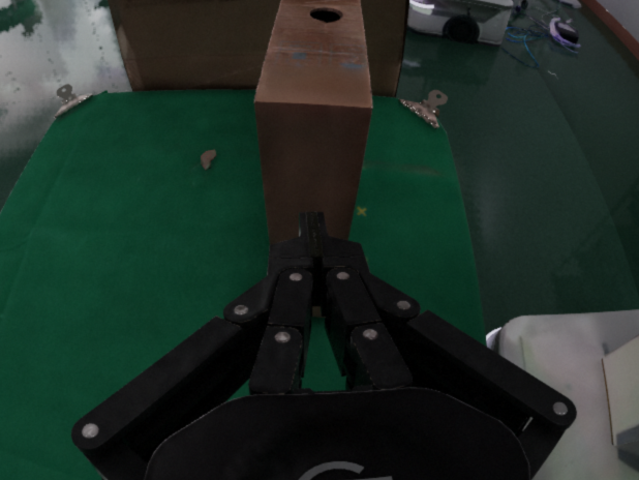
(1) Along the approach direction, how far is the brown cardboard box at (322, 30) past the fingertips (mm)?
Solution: 77 millimeters.
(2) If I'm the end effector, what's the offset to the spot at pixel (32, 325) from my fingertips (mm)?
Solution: Left 284 millimeters / down 180 millimeters / forward 115 millimeters.
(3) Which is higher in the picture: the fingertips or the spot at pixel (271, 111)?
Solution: The spot at pixel (271, 111).
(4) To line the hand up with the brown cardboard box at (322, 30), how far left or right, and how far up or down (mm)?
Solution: Right 9 millimeters / up 83 millimeters.
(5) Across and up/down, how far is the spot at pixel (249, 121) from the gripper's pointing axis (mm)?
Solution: Left 60 millimeters / down 35 millimeters.
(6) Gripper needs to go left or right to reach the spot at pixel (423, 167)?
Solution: Right.
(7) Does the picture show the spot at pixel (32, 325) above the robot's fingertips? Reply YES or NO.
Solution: NO.
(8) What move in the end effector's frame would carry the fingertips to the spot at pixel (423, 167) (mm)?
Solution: Right 159 millimeters / down 72 millimeters / forward 296 millimeters.
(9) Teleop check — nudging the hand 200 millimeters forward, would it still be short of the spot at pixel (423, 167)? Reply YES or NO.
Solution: YES.
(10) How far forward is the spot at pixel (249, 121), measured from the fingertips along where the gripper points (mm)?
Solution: 373 millimeters.
